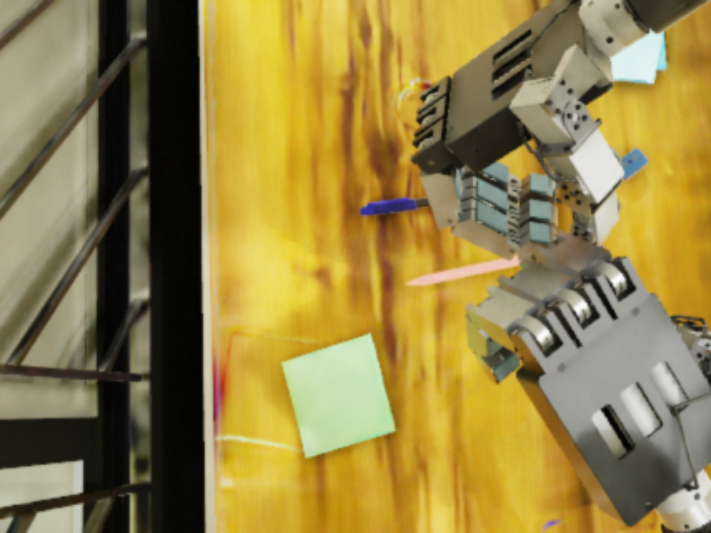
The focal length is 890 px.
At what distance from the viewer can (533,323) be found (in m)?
0.564

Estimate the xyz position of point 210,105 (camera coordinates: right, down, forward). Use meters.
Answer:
(-0.154, -0.170, 0.939)

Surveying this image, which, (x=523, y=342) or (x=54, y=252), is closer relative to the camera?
(x=523, y=342)

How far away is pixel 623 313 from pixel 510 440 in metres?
0.277

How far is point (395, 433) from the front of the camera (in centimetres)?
84.1

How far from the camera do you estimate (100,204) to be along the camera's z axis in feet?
3.208

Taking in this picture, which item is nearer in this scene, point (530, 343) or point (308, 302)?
point (530, 343)

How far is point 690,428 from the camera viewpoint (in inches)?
23.29

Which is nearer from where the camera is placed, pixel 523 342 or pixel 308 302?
pixel 523 342

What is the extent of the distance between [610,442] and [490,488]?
250 millimetres

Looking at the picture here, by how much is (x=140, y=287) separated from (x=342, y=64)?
1.008ft

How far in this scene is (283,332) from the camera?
882 millimetres

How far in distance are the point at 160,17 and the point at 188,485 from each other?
55.0cm

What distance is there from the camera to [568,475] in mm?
799

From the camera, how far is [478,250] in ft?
2.784

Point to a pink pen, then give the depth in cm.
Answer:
(430, 277), 84.5 cm

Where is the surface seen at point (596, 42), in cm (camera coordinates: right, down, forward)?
(16.5, -15.3, 61.0)

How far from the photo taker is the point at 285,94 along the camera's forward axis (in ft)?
3.019
